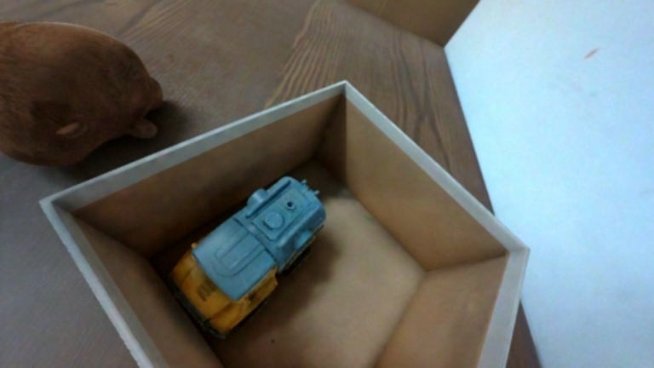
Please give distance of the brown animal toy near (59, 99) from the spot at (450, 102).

53.0cm

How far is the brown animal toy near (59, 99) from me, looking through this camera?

13.7cm

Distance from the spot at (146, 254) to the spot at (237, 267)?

8.8cm

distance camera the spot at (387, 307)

20.0cm

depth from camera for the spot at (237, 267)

11.8cm

